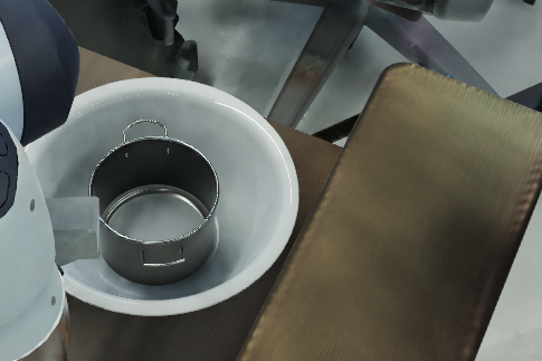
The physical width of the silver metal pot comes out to 10.6 cm.
